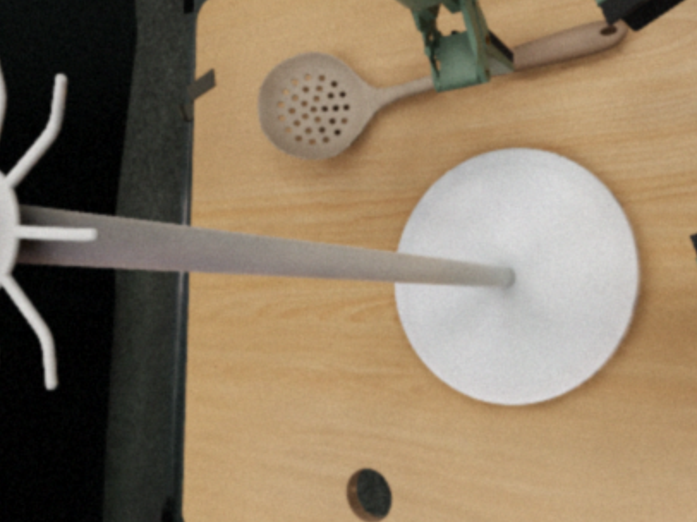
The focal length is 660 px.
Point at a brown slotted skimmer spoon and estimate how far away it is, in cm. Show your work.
Position in the image: (364, 98)
Endpoints: (331, 157), (350, 68)
Size in the image = √((350 − 331)² + (157 − 68)²) = 91 px
True size ≈ 8.6 cm
Distance = focal length × true size ÷ size in the image = 660 × 8.6 ÷ 91 = 62.4 cm
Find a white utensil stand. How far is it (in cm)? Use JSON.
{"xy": [495, 273], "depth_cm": 50.2}
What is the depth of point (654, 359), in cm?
49.1
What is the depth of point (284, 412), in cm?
67.3
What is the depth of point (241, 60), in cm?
70.7
